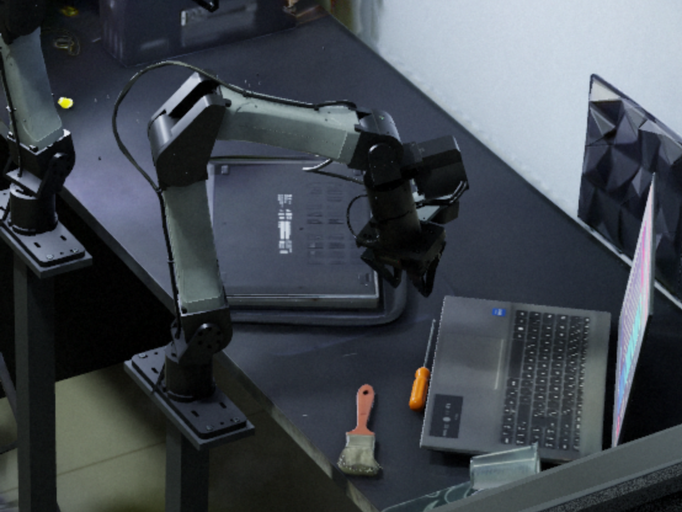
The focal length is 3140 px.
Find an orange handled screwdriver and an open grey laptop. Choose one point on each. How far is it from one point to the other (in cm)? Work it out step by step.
Orange handled screwdriver: pixel (421, 382), depth: about 411.7 cm
Open grey laptop: pixel (486, 409), depth: about 405.8 cm
Gap in the image plane: about 9.1 cm
Depth gap = 411.7 - 405.8 = 5.9 cm
Straight-line distance = sqrt(gap in the image plane^2 + depth gap^2) = sqrt(9.1^2 + 5.9^2) = 10.8 cm
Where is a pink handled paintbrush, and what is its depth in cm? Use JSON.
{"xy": [350, 460], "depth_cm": 396.3}
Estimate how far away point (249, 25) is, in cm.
492.1
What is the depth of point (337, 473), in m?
3.975
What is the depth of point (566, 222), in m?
4.519
